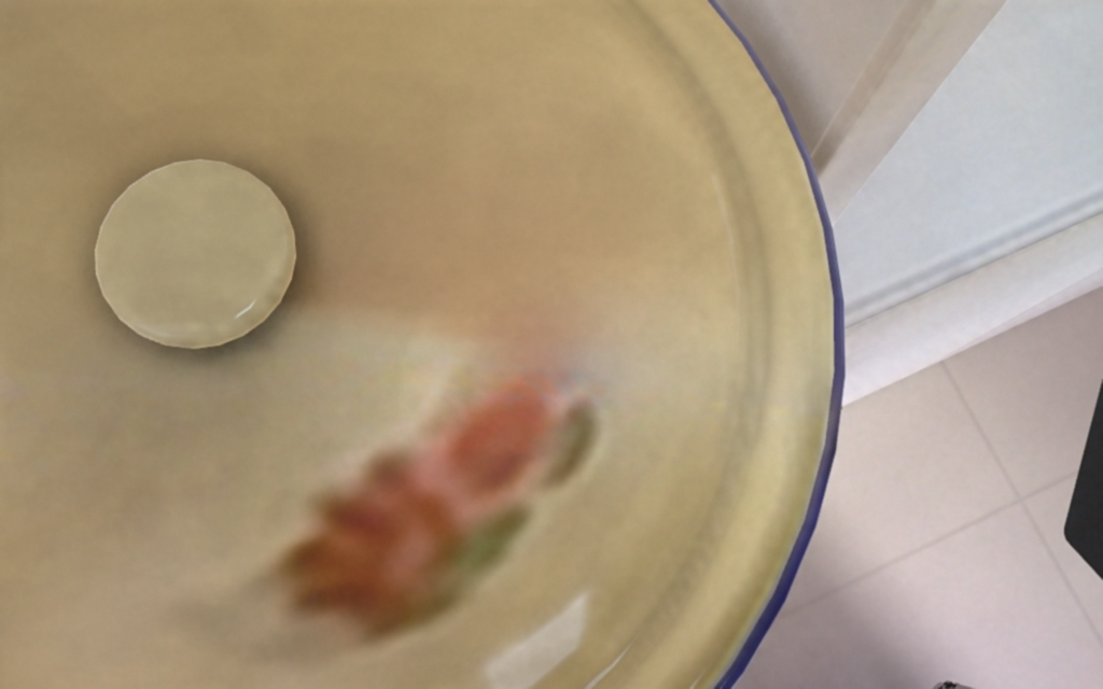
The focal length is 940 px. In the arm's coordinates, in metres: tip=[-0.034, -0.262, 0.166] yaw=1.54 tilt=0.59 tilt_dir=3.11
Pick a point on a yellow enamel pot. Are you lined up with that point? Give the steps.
Yellow enamel pot: at (764, 621)
Going straight down, the gripper lands at: (538, 498)
Gap right in the picture ≈ 0.043 m
Gap up in the picture ≈ -0.020 m
Picture right, in the arm's axes = (cos(yaw), sin(yaw)) = (cos(1.54), sin(1.54)) = (0.031, 1.000)
Picture up, in the arm's axes = (-sin(yaw), cos(yaw)) = (-1.000, 0.031)
Move = gap right × picture right + gap up × picture up = 0.043 × (0.031, 1.000) + (-0.020) × (-1.000, 0.031) = (0.021, 0.042) m
New position = tip + move = (-0.034, -0.262) + (0.021, 0.042) = (-0.013, -0.220) m
Length of the move = √(0.021² + 0.042²) = 0.047 m
Lined up (within 0.02 m)? 0.047 ≥ 0.02, so no
